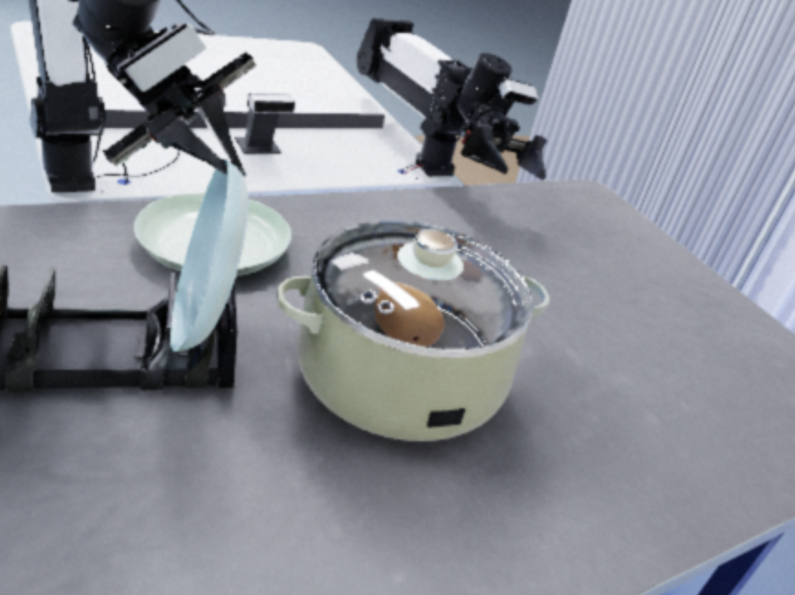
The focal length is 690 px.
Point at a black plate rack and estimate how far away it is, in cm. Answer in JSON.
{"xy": [15, 343], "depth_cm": 69.5}
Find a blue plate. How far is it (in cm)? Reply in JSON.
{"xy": [213, 222], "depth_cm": 76.8}
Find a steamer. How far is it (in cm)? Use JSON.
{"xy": [374, 390], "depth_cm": 66.5}
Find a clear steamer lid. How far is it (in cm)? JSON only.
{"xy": [403, 281], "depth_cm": 68.7}
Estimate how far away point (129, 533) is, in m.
0.569
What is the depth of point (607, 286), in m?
1.098
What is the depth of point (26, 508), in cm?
56.7
